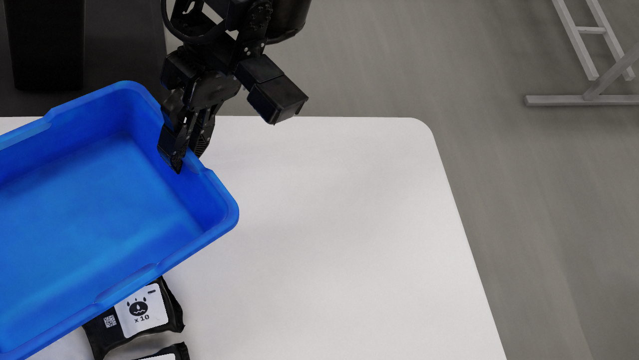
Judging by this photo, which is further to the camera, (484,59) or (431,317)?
(484,59)

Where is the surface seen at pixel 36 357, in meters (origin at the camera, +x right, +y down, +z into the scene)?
(-0.349, 0.219, 0.846)

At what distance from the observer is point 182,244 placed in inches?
33.75

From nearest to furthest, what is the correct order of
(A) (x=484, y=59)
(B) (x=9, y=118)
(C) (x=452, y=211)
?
(B) (x=9, y=118)
(C) (x=452, y=211)
(A) (x=484, y=59)

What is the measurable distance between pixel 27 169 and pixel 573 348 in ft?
5.434

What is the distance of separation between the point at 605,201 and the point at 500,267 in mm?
524

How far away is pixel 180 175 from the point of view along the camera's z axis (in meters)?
0.860

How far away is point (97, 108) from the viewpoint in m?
0.847

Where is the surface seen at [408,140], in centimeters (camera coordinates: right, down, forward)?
(15.5, -6.9, 119.0)

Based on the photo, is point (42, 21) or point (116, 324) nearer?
point (116, 324)

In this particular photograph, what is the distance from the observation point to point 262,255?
3.288 feet

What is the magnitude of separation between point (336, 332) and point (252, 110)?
1179mm

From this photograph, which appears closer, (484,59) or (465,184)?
(465,184)

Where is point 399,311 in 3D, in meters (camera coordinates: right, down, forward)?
(0.120, 0.196, 1.025)

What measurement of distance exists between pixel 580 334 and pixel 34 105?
160.6cm

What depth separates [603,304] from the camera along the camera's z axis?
2088 mm

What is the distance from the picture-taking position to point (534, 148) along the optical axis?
7.614 feet

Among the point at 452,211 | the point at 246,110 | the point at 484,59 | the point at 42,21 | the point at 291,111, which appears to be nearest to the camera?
the point at 291,111

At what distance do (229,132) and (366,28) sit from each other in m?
1.384

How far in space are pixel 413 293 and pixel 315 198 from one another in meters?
0.209

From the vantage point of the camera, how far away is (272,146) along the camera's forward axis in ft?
3.609

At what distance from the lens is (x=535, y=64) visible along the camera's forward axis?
253.1cm

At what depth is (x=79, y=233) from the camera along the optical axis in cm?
82.5
